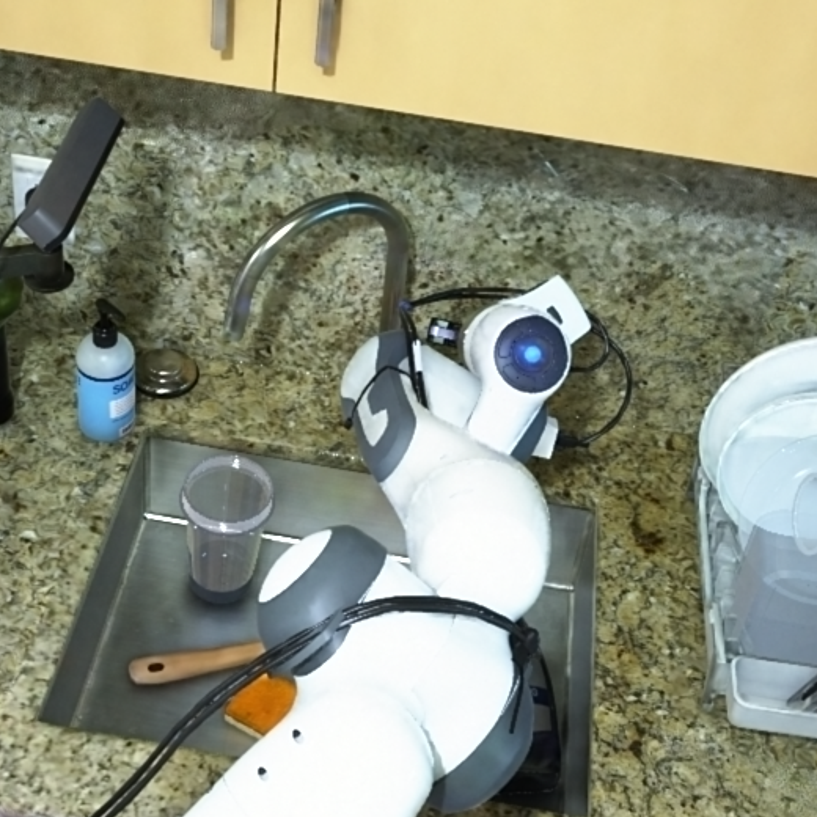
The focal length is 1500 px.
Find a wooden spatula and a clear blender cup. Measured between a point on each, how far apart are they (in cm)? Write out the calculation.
Wooden spatula: pixel (198, 665), depth ~ 164.1 cm
Clear blender cup: pixel (231, 530), depth ~ 161.5 cm
Difference in the image plane ~ 15.7 cm
Depth difference = 164.1 - 161.5 = 2.6 cm
Straight-line distance = sqrt(difference in the image plane**2 + depth difference**2) = sqrt(15.7**2 + 2.6**2) = 15.9 cm
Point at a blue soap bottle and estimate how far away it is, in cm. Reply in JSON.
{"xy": [106, 413], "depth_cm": 164.5}
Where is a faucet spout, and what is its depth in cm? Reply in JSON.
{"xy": [260, 256], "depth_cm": 146.2}
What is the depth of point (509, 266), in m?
1.653
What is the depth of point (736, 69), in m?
1.129
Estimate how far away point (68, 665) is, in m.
1.512
